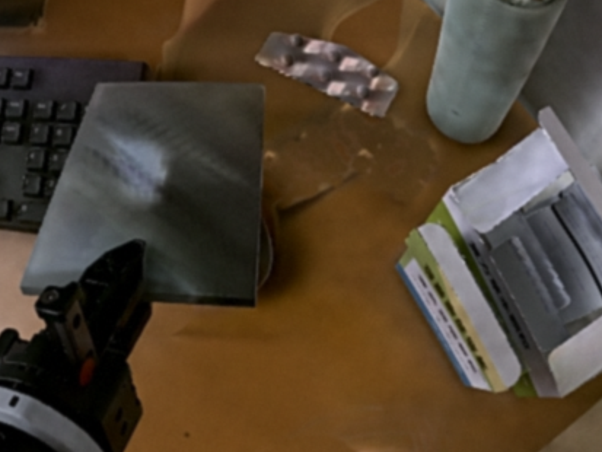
1. Distance of the grey rectangular slab at pixel (x=209, y=169) relative to the spot at pixel (x=241, y=302) (meters)? Reply in plain English.
Taking depth into account, the spot at pixel (x=241, y=302) and the grey rectangular slab at pixel (x=209, y=169) are 0.094 meters apart.
2. Find the distance between the medicine box at pixel (x=473, y=309) and the camera. In meters, please. Reply in plain English.
The distance between the lens and the medicine box at pixel (x=473, y=309) is 0.355 meters.
3. What is the distance between the camera and the spot at pixel (x=241, y=302) (meters)? Reply in plain English.
The estimated depth of the spot at pixel (x=241, y=302) from the camera is 0.307 meters.
4. what depth is the grey rectangular slab at pixel (x=209, y=169) at
In meters, please. Reply in plain English.
Along the camera's viewing axis, the grey rectangular slab at pixel (x=209, y=169) is 0.373 meters out.
